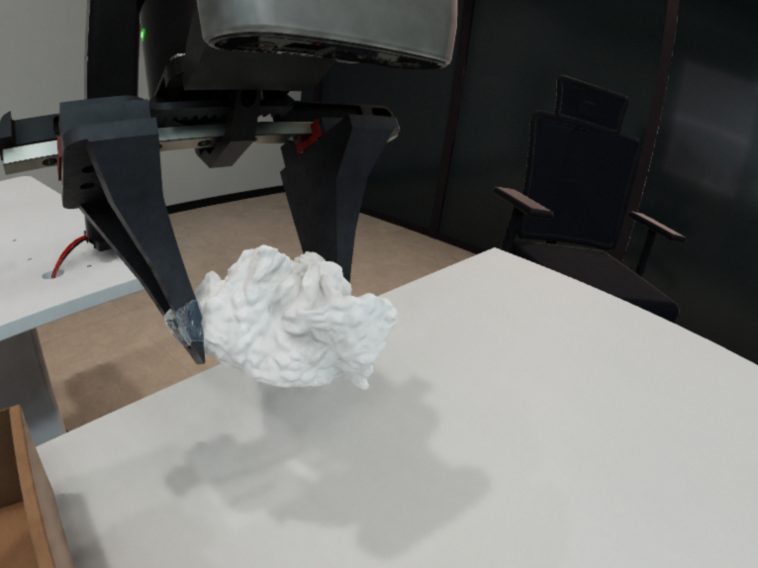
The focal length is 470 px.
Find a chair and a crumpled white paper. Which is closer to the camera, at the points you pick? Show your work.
Chair: pixel (571, 193), depth ≈ 149.3 cm
Crumpled white paper: pixel (336, 331), depth ≈ 15.4 cm
Depths: 15.4 < 149.3
Answer: crumpled white paper
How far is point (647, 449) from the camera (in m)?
0.290
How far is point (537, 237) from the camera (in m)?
1.537
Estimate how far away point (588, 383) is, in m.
0.359
